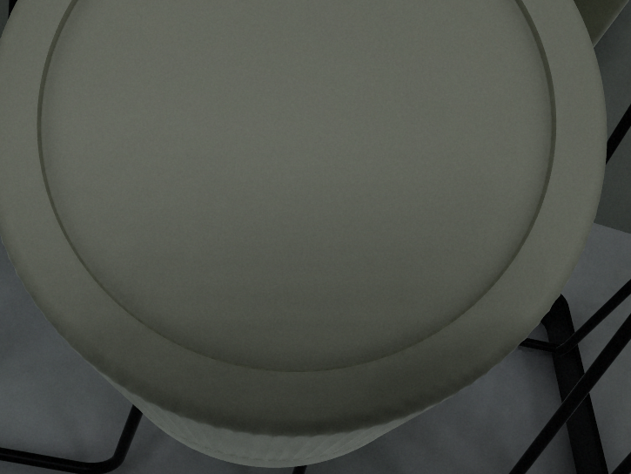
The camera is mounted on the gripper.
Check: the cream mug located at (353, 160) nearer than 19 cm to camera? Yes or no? Yes.
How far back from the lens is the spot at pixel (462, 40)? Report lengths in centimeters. Approximately 12.5 cm.
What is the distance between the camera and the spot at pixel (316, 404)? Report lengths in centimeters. Approximately 11.1 cm.
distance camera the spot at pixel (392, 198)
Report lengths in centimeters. Approximately 11.9 cm.
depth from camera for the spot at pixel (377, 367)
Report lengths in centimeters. Approximately 11.2 cm.
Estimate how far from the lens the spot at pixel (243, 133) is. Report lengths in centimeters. Approximately 12.0 cm.
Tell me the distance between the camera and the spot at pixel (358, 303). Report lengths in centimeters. Approximately 11.6 cm.
